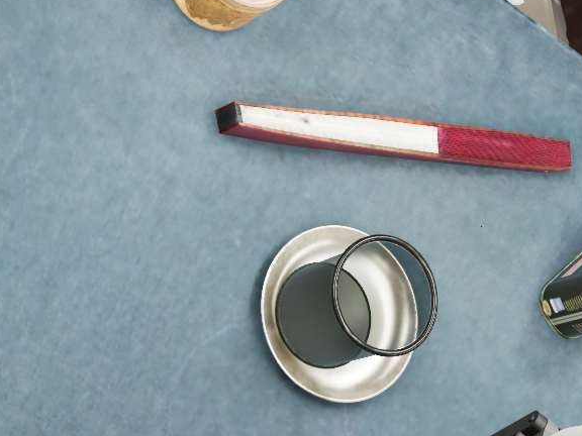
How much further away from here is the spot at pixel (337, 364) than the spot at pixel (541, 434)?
~1.2 feet

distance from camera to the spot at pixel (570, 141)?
~5.4 feet

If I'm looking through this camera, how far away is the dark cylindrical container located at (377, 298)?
~4.9 feet

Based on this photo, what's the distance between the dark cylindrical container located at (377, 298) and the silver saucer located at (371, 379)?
~0.2 feet

